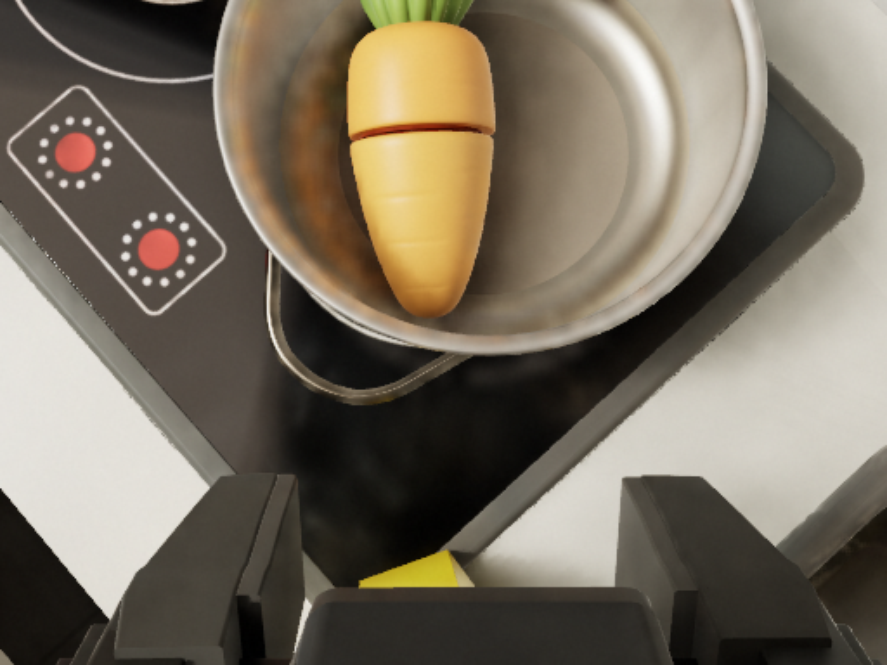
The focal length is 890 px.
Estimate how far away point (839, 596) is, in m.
0.294
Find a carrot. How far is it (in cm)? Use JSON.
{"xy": [432, 265], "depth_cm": 21.7}
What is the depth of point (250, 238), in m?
0.247
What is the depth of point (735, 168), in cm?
19.3
